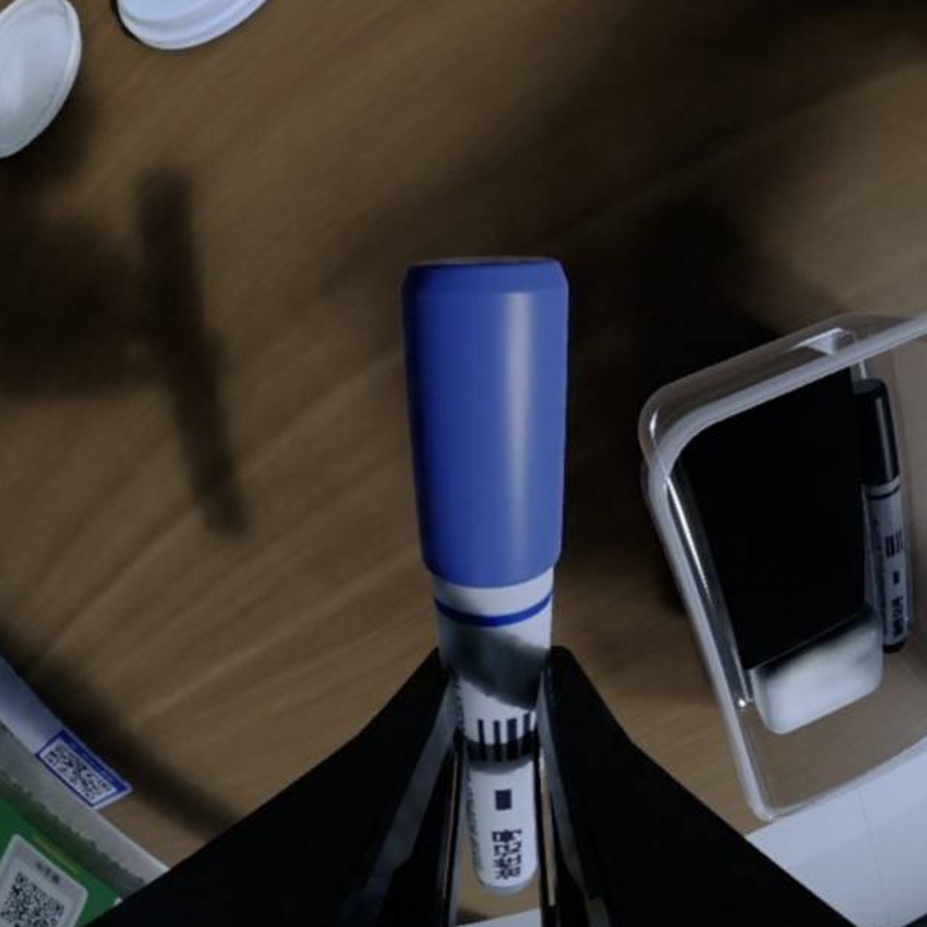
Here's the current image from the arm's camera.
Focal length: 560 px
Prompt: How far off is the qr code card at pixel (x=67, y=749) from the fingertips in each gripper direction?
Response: 33.1 centimetres to the left; 23.0 centimetres down; 10.9 centimetres forward

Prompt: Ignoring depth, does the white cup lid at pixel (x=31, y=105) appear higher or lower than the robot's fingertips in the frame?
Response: Higher

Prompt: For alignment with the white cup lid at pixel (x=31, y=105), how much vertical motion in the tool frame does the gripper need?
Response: 16.8 centimetres up

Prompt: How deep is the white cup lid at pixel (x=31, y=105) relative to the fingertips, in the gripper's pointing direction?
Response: Roughly 13.4 centimetres

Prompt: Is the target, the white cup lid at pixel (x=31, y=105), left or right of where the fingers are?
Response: Left

